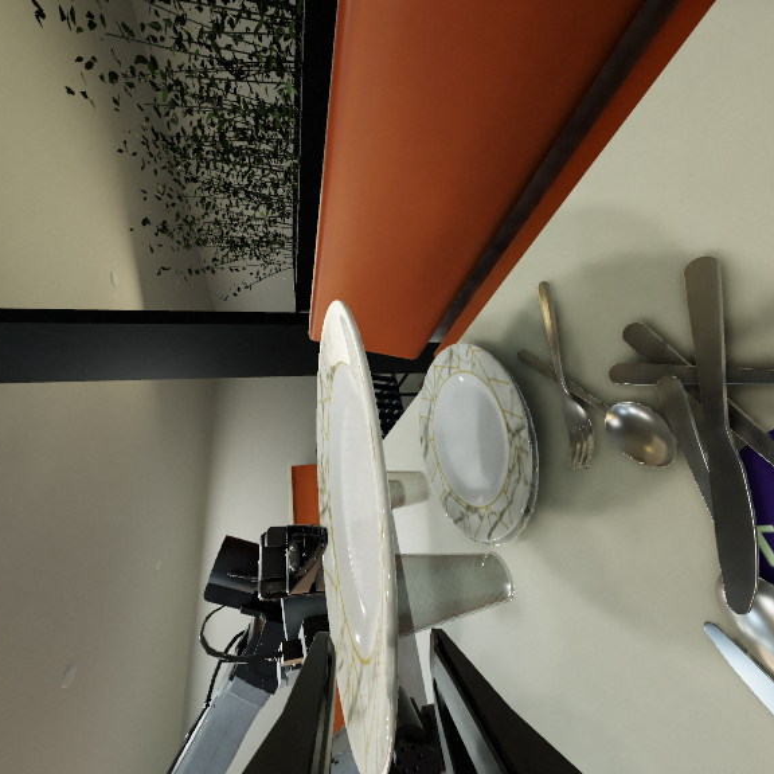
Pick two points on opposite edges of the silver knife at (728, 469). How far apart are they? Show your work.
True size ≈ 20.4 cm
Edge pixels: (702, 256), (746, 614)
Size in pixels = √((746 - 702)² + (614 - 256)²) = 361 px
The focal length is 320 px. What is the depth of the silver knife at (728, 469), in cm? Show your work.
Distance from the camera = focal length × true size / size in pixels = 320 × 20.4 / 361 = 18.1 cm
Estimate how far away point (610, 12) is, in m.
0.431
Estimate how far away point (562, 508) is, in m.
0.305
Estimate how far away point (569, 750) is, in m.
0.306
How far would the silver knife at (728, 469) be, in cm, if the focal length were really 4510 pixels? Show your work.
Distance from the camera = focal length × true size / size in pixels = 4510 × 20.4 / 361 = 254.9 cm
